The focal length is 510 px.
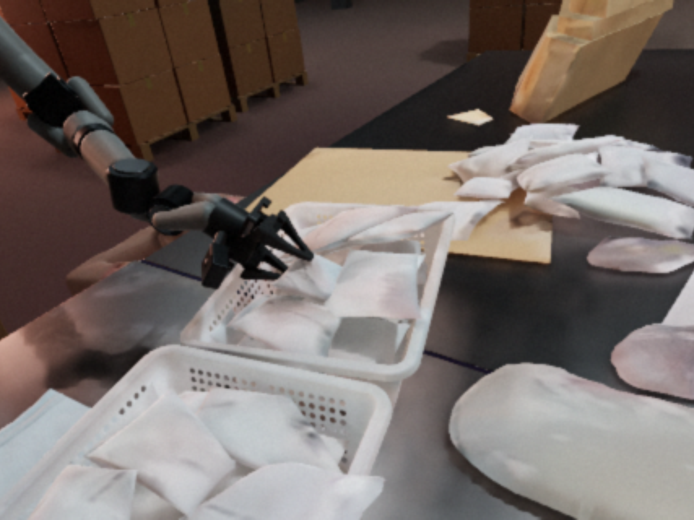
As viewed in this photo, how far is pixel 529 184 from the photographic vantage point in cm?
98.2

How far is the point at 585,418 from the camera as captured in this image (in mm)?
538

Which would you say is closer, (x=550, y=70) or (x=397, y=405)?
(x=397, y=405)

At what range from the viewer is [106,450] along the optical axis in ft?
1.54

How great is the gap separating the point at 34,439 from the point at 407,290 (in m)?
0.50

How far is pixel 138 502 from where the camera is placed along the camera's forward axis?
1.602 feet

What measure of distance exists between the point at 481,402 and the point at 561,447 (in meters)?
0.10

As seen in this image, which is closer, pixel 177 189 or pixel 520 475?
pixel 520 475

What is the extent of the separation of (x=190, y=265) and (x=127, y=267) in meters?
0.14

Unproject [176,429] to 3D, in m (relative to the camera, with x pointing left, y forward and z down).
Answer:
(0.163, 0.488, 0.162)

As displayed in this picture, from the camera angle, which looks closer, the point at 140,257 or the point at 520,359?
the point at 520,359

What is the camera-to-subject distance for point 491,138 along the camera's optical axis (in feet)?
4.72

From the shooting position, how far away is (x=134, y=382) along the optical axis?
1.906 ft

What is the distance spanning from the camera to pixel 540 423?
0.54 m

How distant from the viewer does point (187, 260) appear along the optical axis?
1.03 m

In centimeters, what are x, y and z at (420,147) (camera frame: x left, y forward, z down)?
(-20.7, 144.6, -32.0)

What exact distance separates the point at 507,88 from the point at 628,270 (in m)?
1.24
